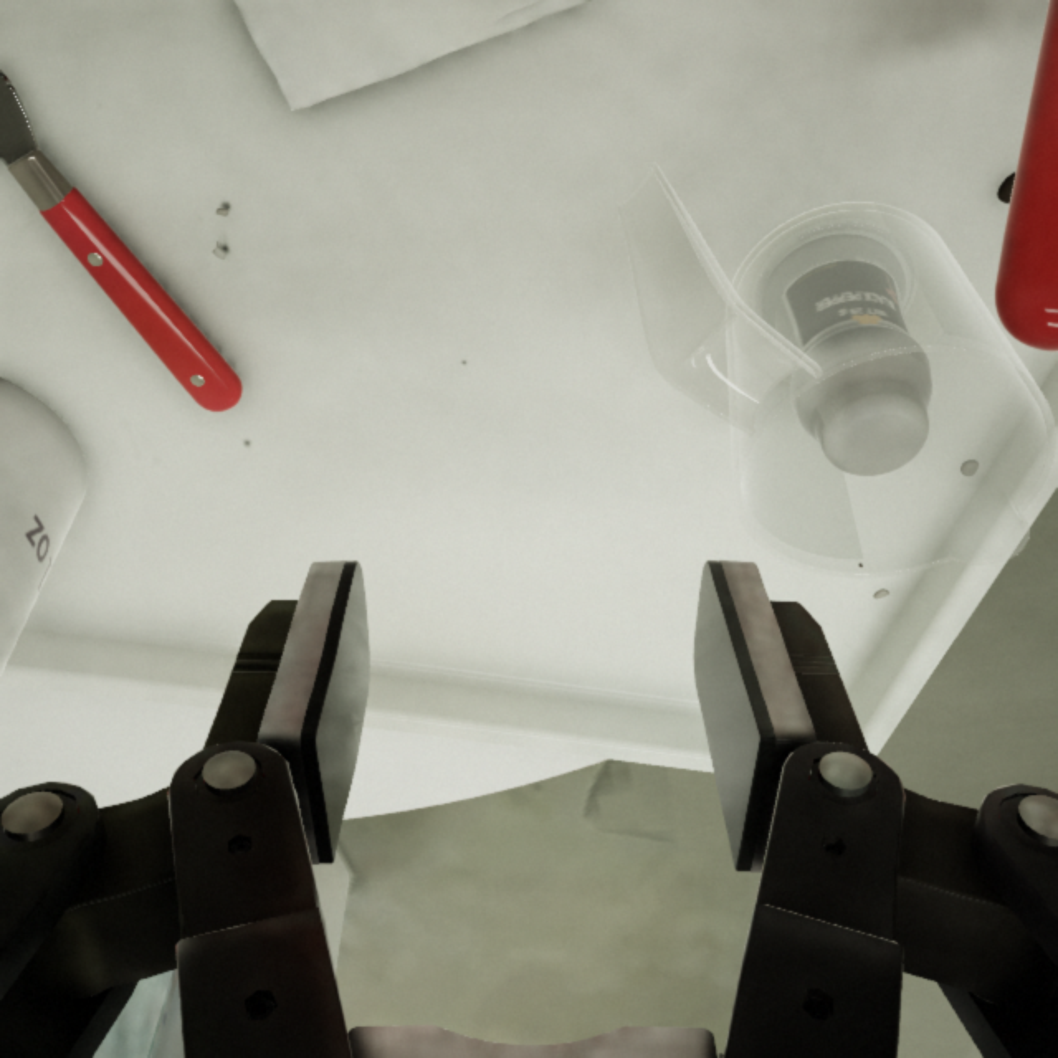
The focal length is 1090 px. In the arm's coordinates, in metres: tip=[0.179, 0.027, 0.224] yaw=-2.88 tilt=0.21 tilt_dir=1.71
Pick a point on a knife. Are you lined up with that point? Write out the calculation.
Knife: at (114, 263)
Spot straight below the gripper: (549, 67)
Gap right in the picture: about -0.132 m
Gap up in the picture: about -0.058 m
Picture right, in the arm's axes = (cos(yaw), sin(yaw)) = (cos(-2.88), sin(-2.88)) = (-0.966, -0.259)
Picture up, in the arm's axes = (-sin(yaw), cos(yaw)) = (0.259, -0.966)
Move = gap right * picture right + gap up * picture up = -0.132 * (-0.966, -0.259) + (-0.058) * (0.259, -0.966) = (0.112, 0.090) m
New position = tip + move = (0.179, 0.027) + (0.112, 0.090) = (0.291, 0.117) m
Length of the move = sqrt(0.112^2 + 0.090^2) = 0.144 m
Lined up (within 0.02 m)? 0.144 >= 0.02, so no
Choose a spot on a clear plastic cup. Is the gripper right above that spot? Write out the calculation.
Clear plastic cup: at (873, 271)
Spot straight below the gripper: (549, 67)
Gap right in the picture: about 0.086 m
Gap up in the picture: about -0.032 m
Picture right, in the arm's axes = (cos(yaw), sin(yaw)) = (cos(-2.88), sin(-2.88)) = (-0.966, -0.259)
Picture up, in the arm's axes = (-sin(yaw), cos(yaw)) = (0.259, -0.966)
Move = gap right * picture right + gap up * picture up = 0.086 * (-0.966, -0.259) + (-0.032) * (0.259, -0.966) = (-0.091, 0.009) m
New position = tip + move = (0.179, 0.027) + (-0.091, 0.009) = (0.088, 0.036) m
Length of the move = sqrt((-0.091)^2 + 0.009^2) = 0.091 m
Lined up (within 0.02 m)? 0.091 >= 0.02, so no
